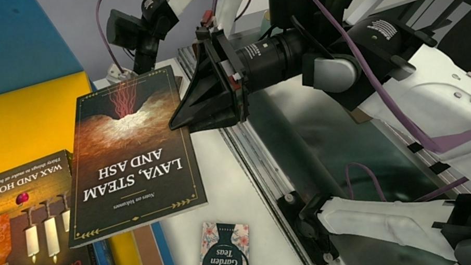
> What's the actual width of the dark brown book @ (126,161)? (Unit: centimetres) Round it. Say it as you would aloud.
fifteen centimetres
